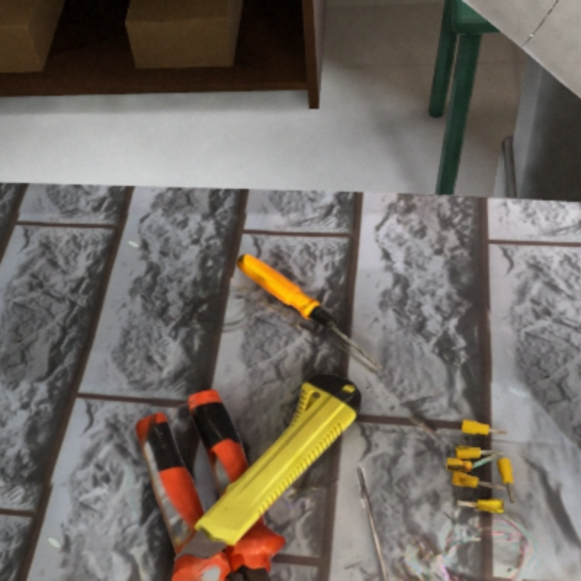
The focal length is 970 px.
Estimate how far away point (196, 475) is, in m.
0.622
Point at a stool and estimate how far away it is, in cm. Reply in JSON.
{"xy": [459, 19], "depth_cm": 135.2}
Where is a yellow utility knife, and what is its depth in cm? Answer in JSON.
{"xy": [315, 416], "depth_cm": 61.4}
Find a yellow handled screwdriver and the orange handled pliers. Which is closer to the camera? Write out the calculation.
Yellow handled screwdriver: at (270, 281), depth ≈ 68.8 cm
Orange handled pliers: at (185, 517), depth ≈ 58.2 cm
Comparison: 58.2 < 68.8
Closer to the camera: orange handled pliers
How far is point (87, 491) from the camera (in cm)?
62.7
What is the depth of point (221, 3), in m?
1.869
